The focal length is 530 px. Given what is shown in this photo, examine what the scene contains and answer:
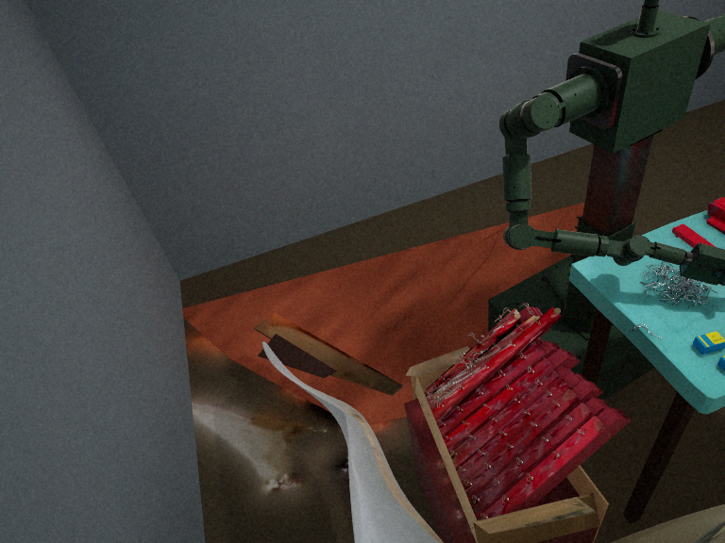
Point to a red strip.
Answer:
[482, 433]

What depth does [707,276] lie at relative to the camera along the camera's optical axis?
1369 millimetres

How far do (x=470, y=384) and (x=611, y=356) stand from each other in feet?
2.586

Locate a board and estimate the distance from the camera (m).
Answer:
[301, 346], 2.374 m

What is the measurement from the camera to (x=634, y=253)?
137.6 centimetres

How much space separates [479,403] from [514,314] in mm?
311

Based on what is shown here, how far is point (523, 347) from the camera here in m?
1.628

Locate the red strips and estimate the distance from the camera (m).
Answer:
(448, 404), 1.708 m

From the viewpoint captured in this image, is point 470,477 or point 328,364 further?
point 328,364

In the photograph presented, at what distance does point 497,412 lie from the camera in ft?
5.385

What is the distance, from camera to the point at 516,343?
1.643 m

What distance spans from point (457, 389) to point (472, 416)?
94 mm

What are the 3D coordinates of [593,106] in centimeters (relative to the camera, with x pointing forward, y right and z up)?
(145.2, 63.9, 45.6)

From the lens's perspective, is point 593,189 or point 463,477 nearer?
point 463,477

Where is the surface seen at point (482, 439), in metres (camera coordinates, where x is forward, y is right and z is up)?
(1.623, 0.372, -0.521)

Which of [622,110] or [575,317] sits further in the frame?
[575,317]

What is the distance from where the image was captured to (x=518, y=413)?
159.7 centimetres

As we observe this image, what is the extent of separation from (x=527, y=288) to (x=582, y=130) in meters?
0.985

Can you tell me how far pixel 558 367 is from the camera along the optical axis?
5.250 ft

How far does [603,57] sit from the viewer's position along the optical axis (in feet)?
4.716
